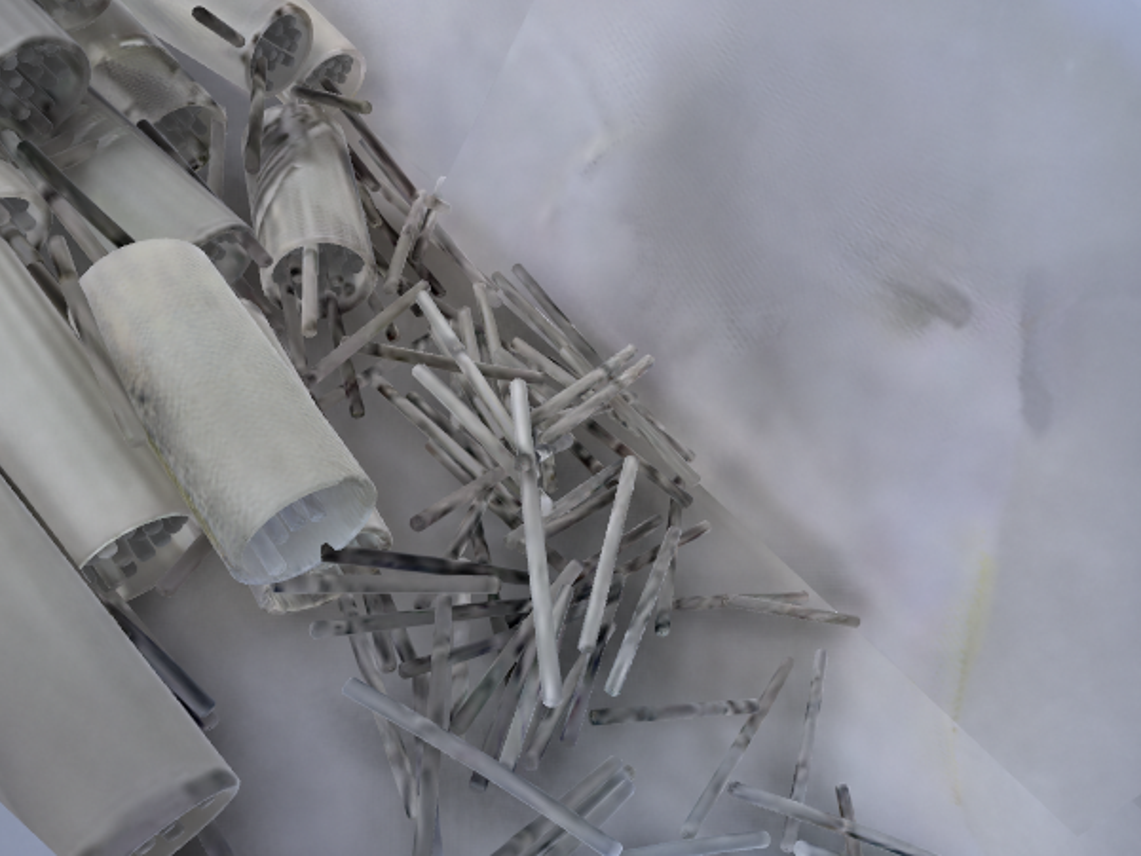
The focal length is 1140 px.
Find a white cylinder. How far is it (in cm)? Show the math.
Location: (261, 441)
Opposite edges: (116, 250), (320, 556)
Size in the image = sqrt((320 - 116)**2 + (556 - 250)**2) = 368 px
Real size ~ 4.9 cm
Distance from the camera = focal length * real size / size in the image = 1140 * 4.9 / 368 = 15.2 cm
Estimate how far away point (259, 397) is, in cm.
14.5
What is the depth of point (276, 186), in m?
0.210
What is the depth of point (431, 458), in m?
0.208
